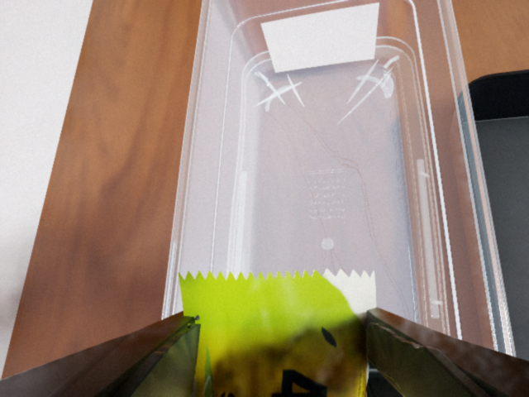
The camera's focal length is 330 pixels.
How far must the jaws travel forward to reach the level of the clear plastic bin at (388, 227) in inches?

The forward distance from the fingertips along the gripper's axis to the clear plastic bin at (388, 227) is 5.7 in.

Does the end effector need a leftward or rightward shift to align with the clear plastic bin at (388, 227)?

To bring the tool in line with the clear plastic bin at (388, 227), nudge it right.

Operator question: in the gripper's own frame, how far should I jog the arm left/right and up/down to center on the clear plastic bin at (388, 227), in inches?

Aligning the claw with the clear plastic bin at (388, 227) in the gripper's frame takes 3.3 in right and 0.7 in down.

